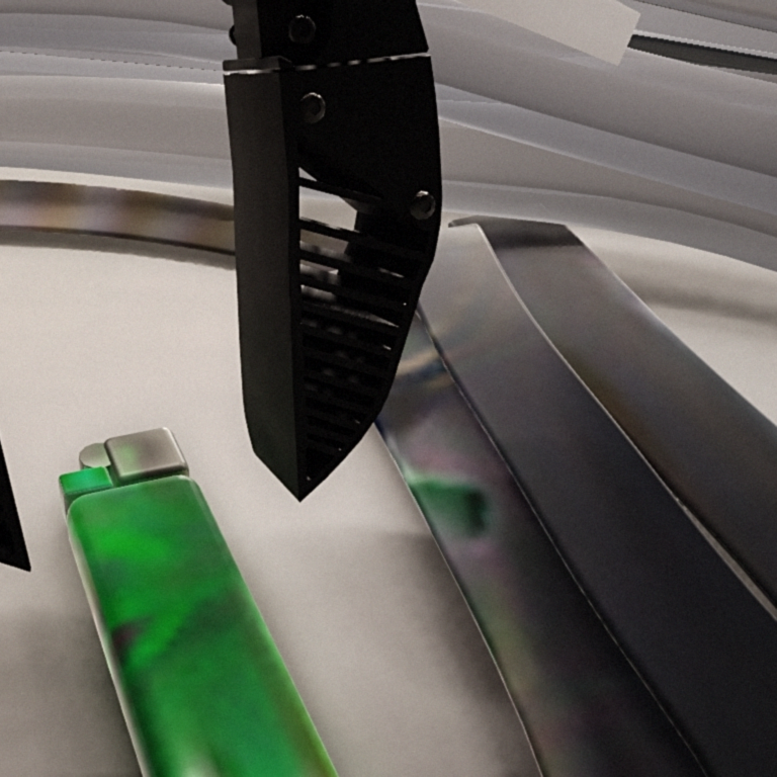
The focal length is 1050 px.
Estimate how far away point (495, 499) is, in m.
0.17
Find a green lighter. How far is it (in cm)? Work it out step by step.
Pixel: (150, 618)
Edge pixels: (107, 661), (250, 593)
Apparent span = sqrt((250 - 107)^2 + (661 - 593)^2) = 158 px
Real span ≈ 2.3 cm
Distance = focal length * real span / apparent span = 1050 * 2.3 / 158 = 15.3 cm
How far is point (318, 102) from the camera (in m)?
0.14
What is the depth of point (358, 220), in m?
0.17
